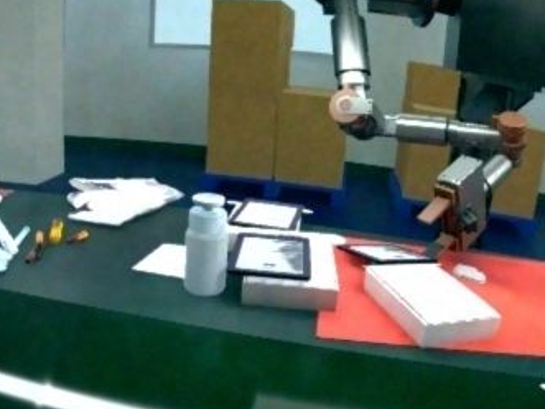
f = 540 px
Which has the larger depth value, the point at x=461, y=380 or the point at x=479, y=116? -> the point at x=479, y=116
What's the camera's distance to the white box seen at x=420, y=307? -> ~26.1 in
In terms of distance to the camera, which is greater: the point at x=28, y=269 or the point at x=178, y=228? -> the point at x=178, y=228
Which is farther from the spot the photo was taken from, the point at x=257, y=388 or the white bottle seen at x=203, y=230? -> the white bottle seen at x=203, y=230
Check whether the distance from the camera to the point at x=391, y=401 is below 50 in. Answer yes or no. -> yes
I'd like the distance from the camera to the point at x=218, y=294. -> ~28.7 in
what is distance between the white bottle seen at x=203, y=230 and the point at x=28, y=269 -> ~11.3 in
